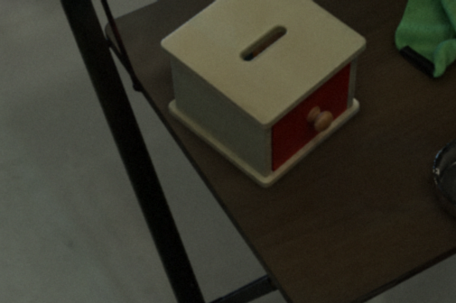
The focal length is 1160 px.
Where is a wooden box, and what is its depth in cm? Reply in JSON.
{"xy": [282, 105], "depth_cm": 110.7}
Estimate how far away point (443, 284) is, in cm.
194.0
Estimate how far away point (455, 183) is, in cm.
119.2
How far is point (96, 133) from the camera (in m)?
2.11
